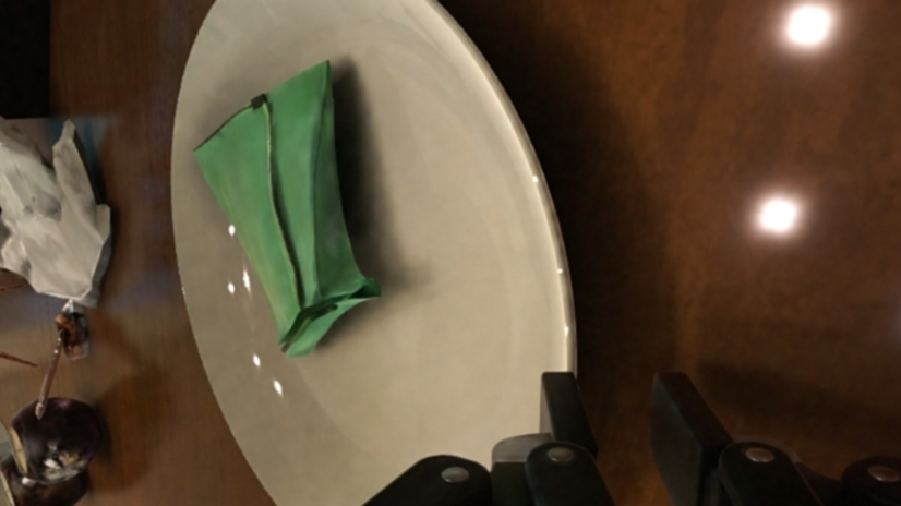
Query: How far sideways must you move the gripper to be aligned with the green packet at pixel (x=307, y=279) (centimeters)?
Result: left: 8.7 cm
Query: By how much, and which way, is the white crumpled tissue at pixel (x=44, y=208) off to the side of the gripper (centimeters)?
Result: left: 29.9 cm
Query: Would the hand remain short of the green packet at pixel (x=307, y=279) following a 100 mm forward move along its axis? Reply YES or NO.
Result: NO
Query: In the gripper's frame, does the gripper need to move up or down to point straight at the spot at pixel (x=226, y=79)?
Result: up
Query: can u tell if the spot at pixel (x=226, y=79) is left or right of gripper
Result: left
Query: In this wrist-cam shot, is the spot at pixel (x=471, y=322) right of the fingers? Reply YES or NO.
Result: NO
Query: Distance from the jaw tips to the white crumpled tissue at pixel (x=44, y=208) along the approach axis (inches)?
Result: about 11.7 in
